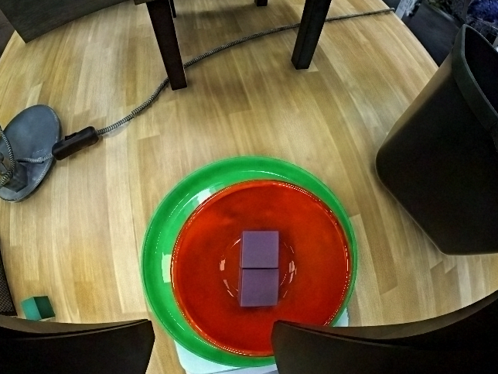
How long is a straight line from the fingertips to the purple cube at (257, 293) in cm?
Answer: Approx. 7.3 cm.
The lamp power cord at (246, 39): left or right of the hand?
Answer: Right.
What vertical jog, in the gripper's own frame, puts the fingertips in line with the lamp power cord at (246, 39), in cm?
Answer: 19.2 cm up.
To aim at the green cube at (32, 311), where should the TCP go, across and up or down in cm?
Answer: 19.1 cm to the left, 10.7 cm down.
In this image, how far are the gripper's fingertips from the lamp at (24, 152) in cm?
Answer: Approx. 31.9 cm.
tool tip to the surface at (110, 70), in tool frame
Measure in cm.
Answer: 15.0 cm to the left, 15.1 cm up, 26.2 cm forward.
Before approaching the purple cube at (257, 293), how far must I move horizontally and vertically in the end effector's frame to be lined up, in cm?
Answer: 2.8 cm to the right, 3.2 cm down.
